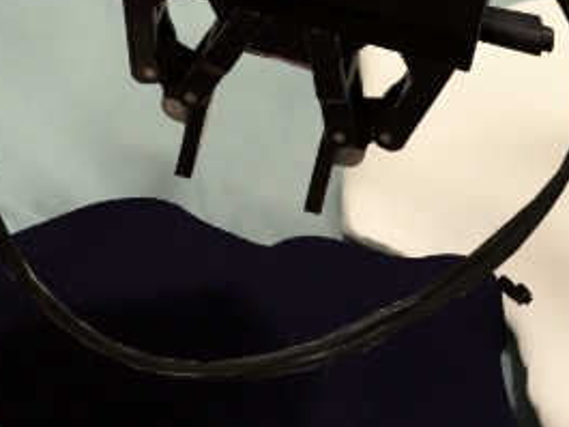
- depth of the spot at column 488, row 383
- Approx. 1.87 meters.
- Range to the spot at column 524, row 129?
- Approx. 1.99 meters.
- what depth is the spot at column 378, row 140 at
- Approx. 1.71 meters.
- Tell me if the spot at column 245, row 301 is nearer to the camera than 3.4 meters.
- Yes.
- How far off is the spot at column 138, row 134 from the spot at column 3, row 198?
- Approx. 0.08 meters.
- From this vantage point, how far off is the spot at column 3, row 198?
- Approx. 1.96 meters.
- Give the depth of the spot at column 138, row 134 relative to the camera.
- Approx. 2.00 meters.
